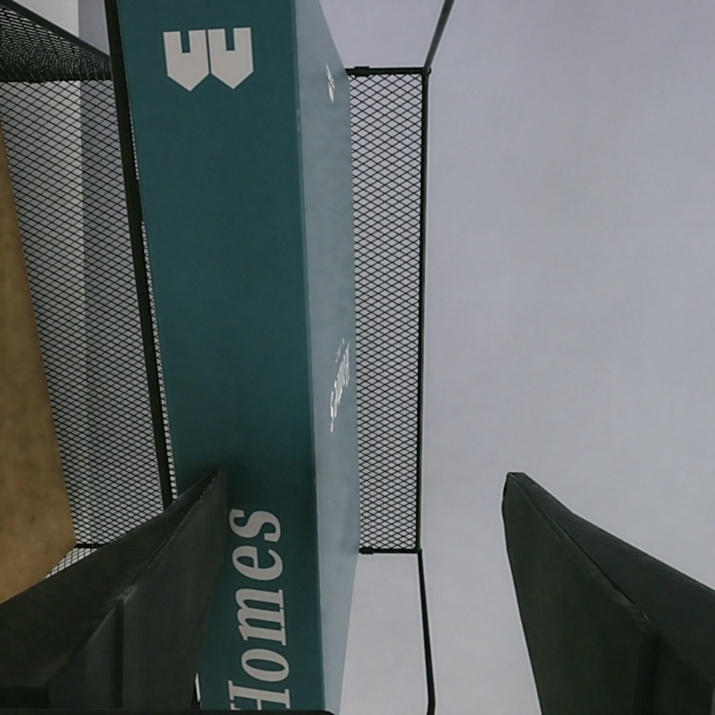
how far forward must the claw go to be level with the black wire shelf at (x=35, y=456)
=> 169 millimetres.
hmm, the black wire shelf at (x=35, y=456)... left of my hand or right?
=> Left.
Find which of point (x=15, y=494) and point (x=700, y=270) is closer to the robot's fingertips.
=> Point (x=15, y=494).
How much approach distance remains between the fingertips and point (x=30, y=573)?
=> 154 millimetres.
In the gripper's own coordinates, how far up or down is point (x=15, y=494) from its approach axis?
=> Down 54 millimetres.
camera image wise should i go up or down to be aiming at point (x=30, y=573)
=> Down.
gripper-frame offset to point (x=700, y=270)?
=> Right 266 millimetres, up 75 millimetres, forward 281 millimetres.
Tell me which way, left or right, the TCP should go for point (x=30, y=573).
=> Left.
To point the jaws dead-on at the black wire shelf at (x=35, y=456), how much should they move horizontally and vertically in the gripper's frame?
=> Left 196 millimetres, down 38 millimetres.
